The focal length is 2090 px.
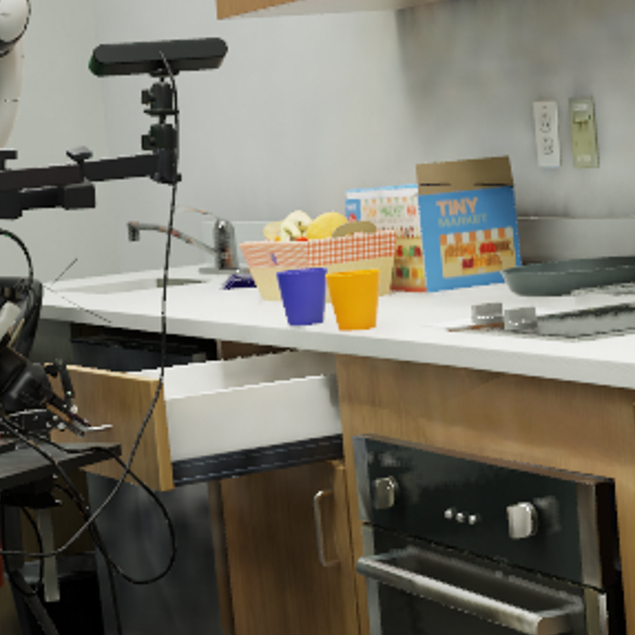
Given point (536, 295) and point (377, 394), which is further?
point (536, 295)

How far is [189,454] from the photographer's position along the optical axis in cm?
283.4

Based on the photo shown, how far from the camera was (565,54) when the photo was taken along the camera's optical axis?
3.423 metres

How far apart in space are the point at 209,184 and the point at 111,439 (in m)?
1.959

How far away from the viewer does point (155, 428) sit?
2781mm

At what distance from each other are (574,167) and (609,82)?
17.5 centimetres

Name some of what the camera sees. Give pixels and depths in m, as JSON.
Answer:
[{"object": "blue cup", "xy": [310, 286], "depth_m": 2.973}]

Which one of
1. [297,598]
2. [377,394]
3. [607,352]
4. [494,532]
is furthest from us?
[297,598]

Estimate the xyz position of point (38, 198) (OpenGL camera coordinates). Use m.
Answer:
(-0.336, 0.144, -2.527)

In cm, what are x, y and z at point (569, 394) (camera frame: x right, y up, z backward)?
(28.6, -8.8, -236.1)

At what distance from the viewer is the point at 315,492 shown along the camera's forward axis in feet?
9.821

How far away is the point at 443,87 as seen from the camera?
379.8cm

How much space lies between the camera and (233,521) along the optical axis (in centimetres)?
328.4

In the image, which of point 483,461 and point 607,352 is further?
point 483,461

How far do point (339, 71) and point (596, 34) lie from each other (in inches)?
36.43

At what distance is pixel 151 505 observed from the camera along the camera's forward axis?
139.94 inches

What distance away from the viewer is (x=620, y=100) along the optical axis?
3295mm

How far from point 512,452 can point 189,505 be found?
3.328 ft
